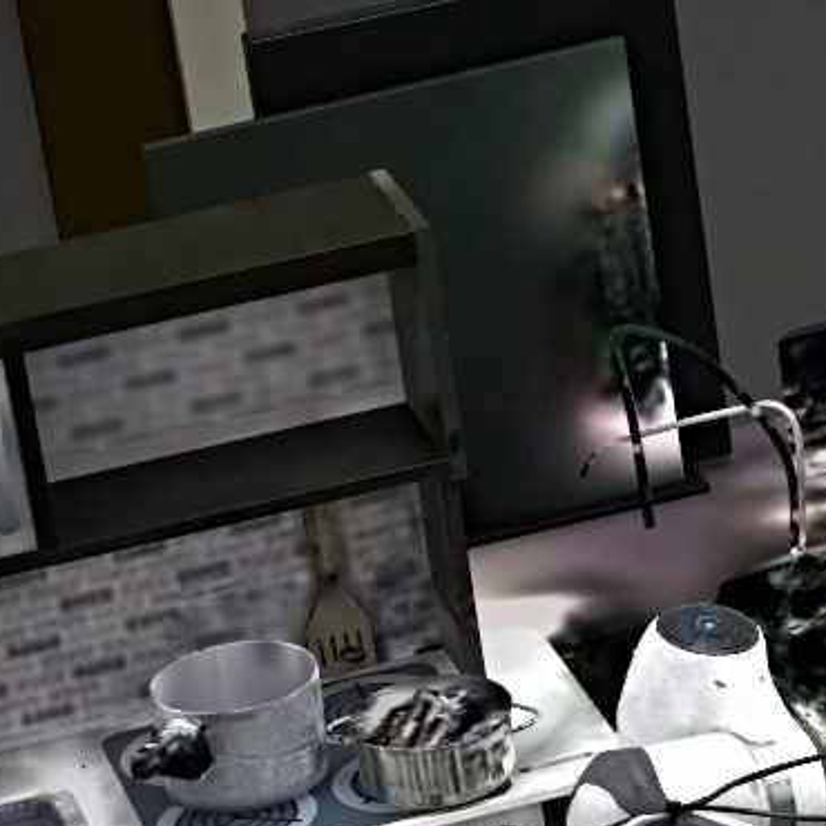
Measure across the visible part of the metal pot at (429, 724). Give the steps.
Real size ≈ 11.9 cm
Opposite edges: (348, 725), (511, 698)
Apparent size = √((511 - 348)² + (725 - 698)²) = 165 px
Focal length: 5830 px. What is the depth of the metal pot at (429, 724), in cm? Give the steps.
Depth = focal length × real size / apparent size = 5830 × 11.9 / 165 = 420.5 cm
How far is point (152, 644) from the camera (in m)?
4.366
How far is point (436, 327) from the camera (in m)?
4.195
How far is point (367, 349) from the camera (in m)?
4.321
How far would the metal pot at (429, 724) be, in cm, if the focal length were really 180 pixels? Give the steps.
Depth = focal length × real size / apparent size = 180 × 11.9 / 165 = 13.0 cm
